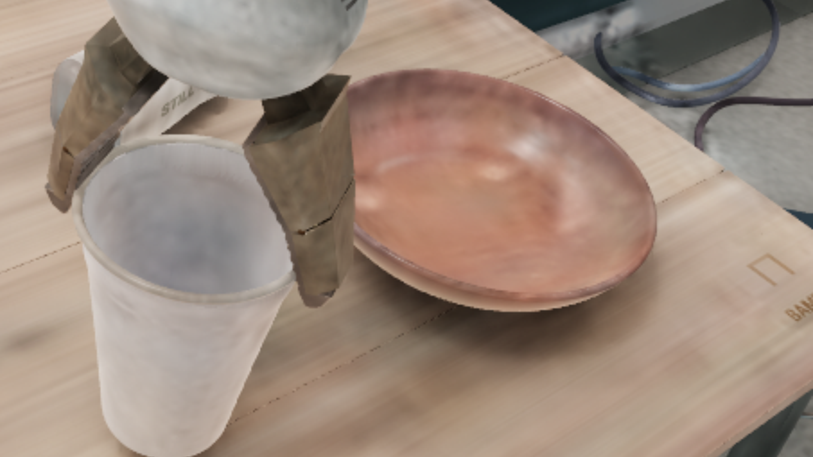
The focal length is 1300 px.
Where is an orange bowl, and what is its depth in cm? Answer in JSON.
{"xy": [449, 219], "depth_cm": 79.2}
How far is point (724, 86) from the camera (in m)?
1.840
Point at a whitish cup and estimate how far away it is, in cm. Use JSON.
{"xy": [196, 264], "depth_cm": 62.4}
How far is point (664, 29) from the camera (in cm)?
193.6
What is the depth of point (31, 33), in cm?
89.2
